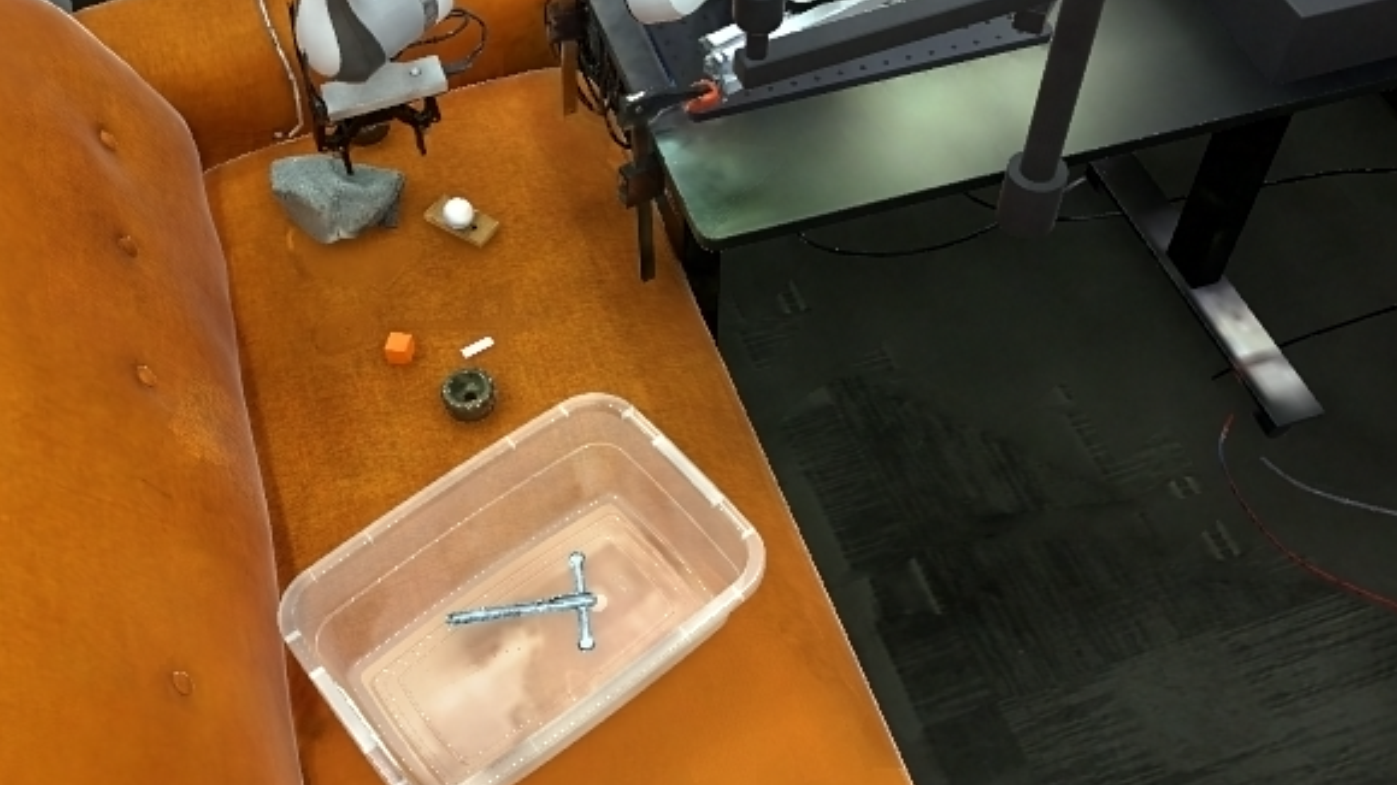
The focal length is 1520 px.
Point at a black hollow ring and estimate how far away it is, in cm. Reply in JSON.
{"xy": [463, 384], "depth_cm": 170.2}
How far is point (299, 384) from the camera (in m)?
1.741
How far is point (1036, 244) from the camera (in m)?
2.428
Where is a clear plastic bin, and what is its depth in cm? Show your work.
Position in the image: (398, 576)
Opposite edges: (344, 724), (700, 469)
Apparent size = sqrt((700 - 344)^2 + (724 - 469)^2) = 438 px
Physical size: about 40.6 cm
Distance from the camera = focal length * physical size / apparent size = 1520 * 40.6 / 438 = 140.9 cm
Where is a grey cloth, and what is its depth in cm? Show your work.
Position in the image: (348, 205)
Opposite edges: (272, 188), (396, 213)
Apparent size = sqrt((396 - 272)^2 + (213 - 188)^2) = 126 px
Physical size: about 15.2 cm
Distance from the camera = focal length * physical size / apparent size = 1520 * 15.2 / 126 = 183.4 cm
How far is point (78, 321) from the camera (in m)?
1.437
